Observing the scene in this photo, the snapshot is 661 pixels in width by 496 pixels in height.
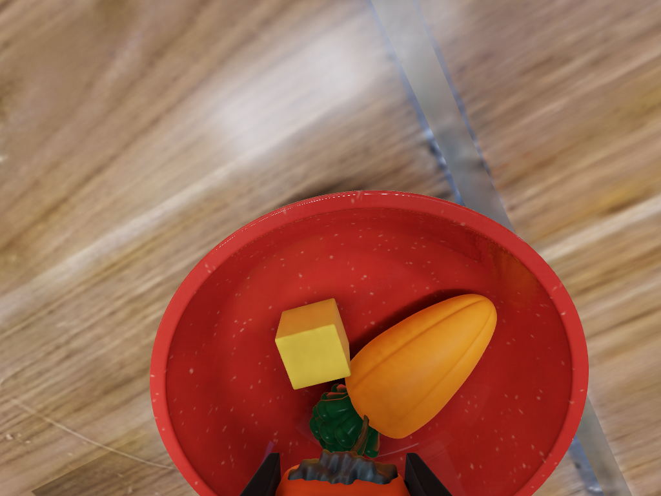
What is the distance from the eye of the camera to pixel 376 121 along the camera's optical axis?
0.17m

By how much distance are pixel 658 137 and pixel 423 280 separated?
0.12m

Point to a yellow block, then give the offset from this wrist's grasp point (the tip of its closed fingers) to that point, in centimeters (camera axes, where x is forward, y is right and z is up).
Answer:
(305, 349), offset (4.4, -1.4, 2.6)

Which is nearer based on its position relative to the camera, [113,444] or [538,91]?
[538,91]

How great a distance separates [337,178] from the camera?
0.18m

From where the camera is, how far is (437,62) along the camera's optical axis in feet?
0.54

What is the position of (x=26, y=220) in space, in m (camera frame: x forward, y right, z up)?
(0.186, -0.142, 0.013)

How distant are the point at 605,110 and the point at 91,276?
246 millimetres

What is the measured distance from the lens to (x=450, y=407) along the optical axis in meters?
0.20

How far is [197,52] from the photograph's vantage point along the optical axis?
0.536 feet

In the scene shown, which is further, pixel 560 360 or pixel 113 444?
pixel 113 444

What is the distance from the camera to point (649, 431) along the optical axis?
0.22 meters

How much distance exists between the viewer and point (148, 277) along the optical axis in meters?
0.20

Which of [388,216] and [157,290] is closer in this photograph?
[388,216]

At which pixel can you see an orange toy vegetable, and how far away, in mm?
[406, 396], 160 mm

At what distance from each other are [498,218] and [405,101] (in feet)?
0.23

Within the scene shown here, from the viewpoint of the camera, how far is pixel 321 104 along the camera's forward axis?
0.556ft

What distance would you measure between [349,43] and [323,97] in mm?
23

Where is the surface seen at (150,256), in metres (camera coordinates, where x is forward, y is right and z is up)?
(0.191, -0.086, -0.004)
